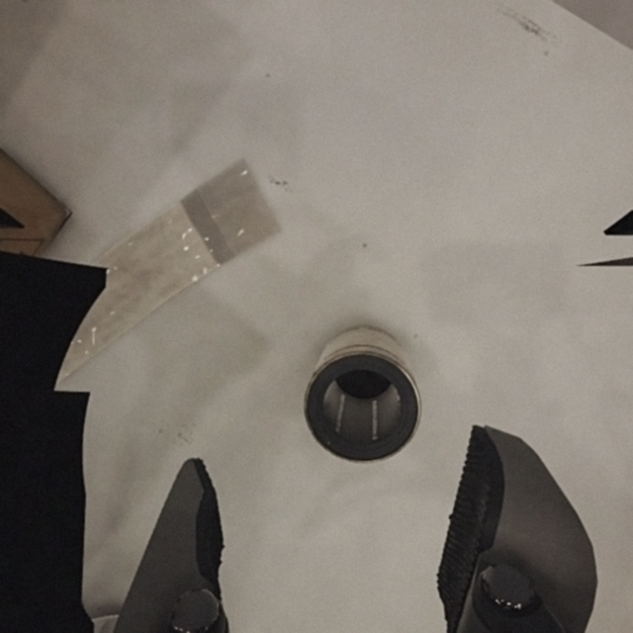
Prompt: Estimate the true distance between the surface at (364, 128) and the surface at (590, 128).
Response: 11.7 centimetres.

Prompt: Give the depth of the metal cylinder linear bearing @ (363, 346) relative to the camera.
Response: 21.1 centimetres.

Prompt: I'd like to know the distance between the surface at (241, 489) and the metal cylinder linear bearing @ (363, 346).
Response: 14.5 centimetres.

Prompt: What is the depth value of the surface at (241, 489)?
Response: 29.5 centimetres.

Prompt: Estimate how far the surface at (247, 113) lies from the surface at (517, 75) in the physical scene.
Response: 14.5 centimetres.

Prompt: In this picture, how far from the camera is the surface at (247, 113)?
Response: 26.1 centimetres.

